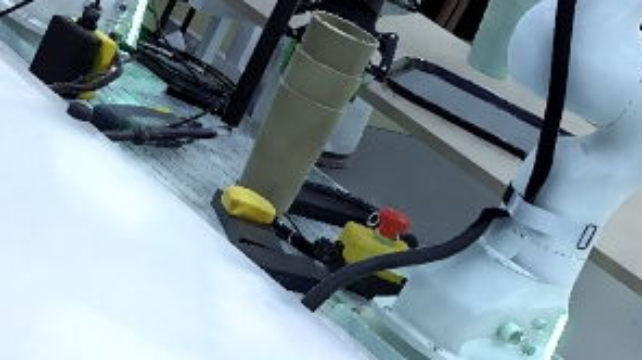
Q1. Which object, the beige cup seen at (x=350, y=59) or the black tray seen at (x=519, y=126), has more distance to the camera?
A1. The black tray

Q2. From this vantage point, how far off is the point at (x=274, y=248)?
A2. Approx. 2.3 m

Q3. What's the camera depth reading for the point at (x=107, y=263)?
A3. Approx. 1.9 m

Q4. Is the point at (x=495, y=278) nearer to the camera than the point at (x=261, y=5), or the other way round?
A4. The point at (x=495, y=278)

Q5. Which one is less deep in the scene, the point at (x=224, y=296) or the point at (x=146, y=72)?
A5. The point at (x=224, y=296)

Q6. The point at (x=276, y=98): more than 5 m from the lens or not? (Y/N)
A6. N

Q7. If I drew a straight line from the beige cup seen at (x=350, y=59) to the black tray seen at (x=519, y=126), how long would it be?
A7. Approx. 0.5 m

